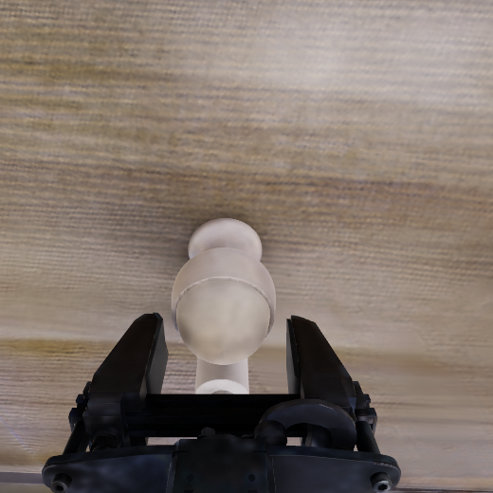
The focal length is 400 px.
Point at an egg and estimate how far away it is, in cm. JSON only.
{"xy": [222, 320], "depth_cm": 16.0}
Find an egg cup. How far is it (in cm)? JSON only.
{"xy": [238, 247], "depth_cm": 21.6}
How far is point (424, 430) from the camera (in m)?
0.32
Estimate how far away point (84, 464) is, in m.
0.11
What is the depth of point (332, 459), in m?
0.11
